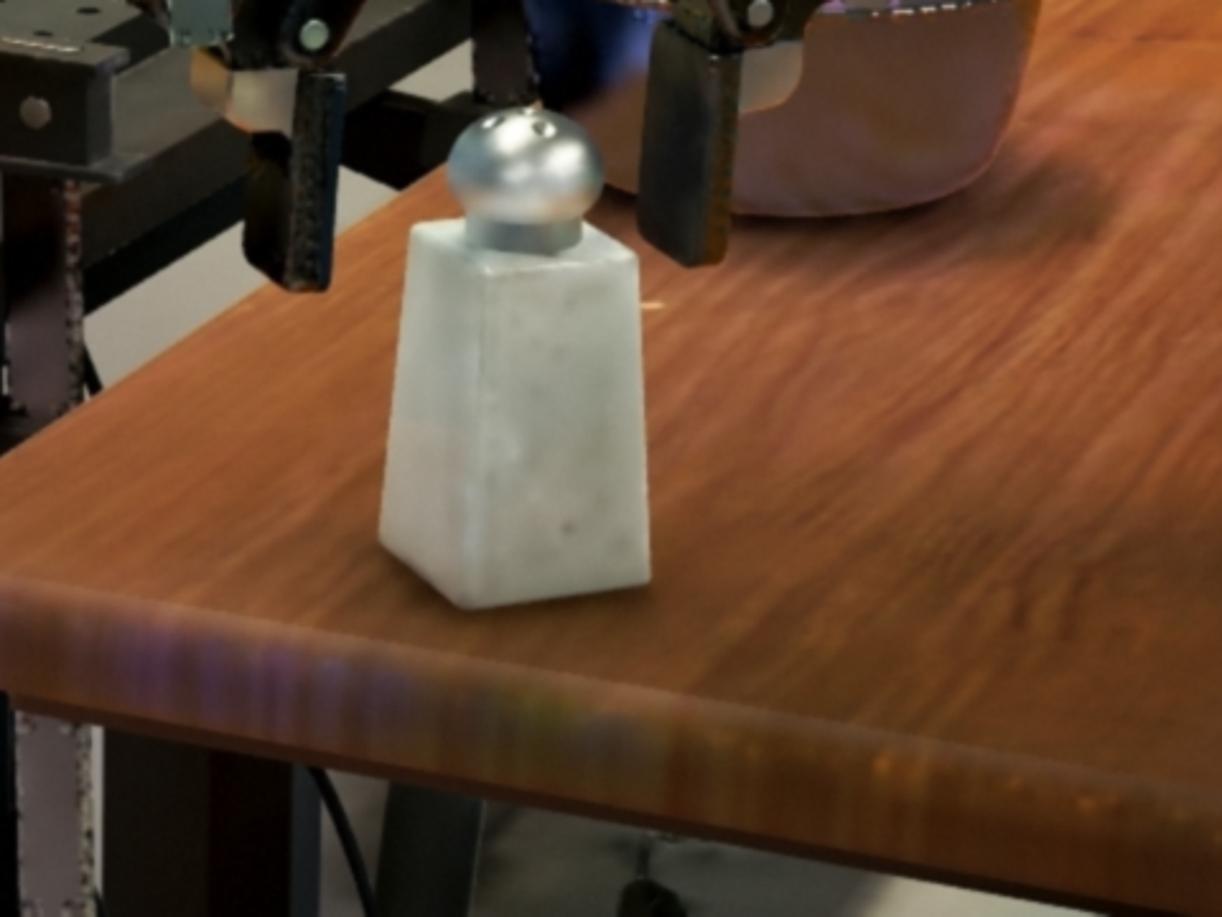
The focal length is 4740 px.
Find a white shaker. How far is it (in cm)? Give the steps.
Position in the image: (487, 429)
Endpoints: (497, 112), (517, 603)
Apparent span = sqrt((517 - 497)^2 + (603 - 112)^2) = 491 px
Real span ≈ 8.0 cm
Distance = focal length * real span / apparent span = 4740 * 8.0 / 491 = 77.2 cm
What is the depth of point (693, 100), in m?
0.776
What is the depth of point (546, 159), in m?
0.763
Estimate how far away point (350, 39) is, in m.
1.171
